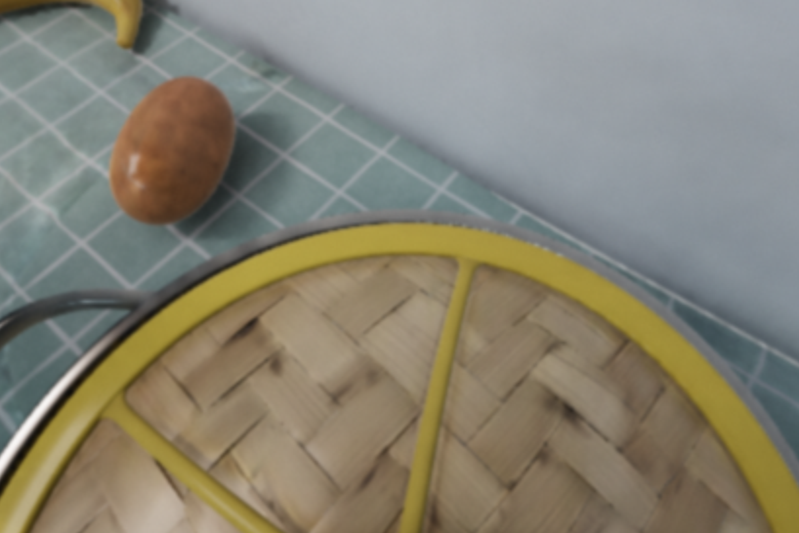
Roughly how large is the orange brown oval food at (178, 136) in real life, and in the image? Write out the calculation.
Physical span ≈ 8.9 cm
Endpoints: (137, 220), (207, 80)
Span in pixels = √((207 − 137)² + (220 − 80)²) = 157 px
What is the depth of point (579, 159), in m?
0.254
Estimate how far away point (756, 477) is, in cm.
13.3
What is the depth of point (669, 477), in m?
0.127
